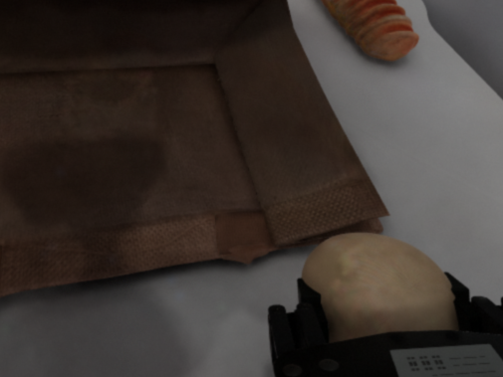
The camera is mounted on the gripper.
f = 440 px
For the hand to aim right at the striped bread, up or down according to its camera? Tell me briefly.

Move up in the image.

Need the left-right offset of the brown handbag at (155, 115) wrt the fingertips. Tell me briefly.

That's 12.3 cm left.

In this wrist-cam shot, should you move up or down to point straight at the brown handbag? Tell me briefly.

Up.

